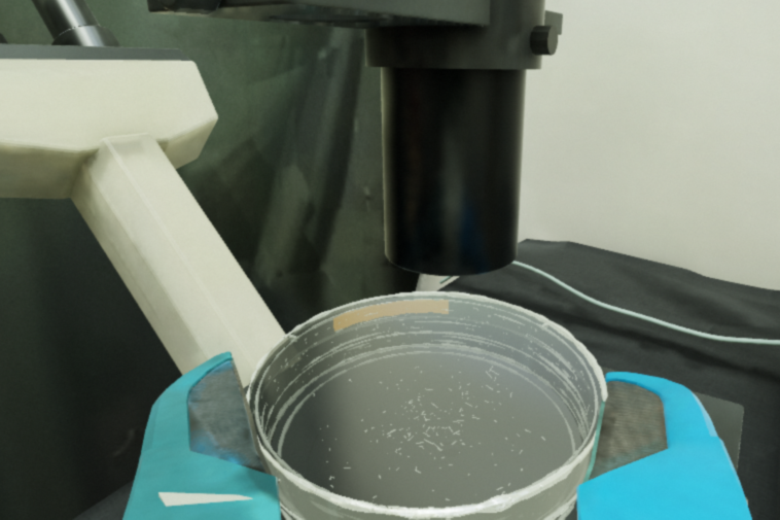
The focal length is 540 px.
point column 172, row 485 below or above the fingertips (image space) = below
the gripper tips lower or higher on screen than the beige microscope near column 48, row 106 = lower
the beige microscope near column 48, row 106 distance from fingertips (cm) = 23.5
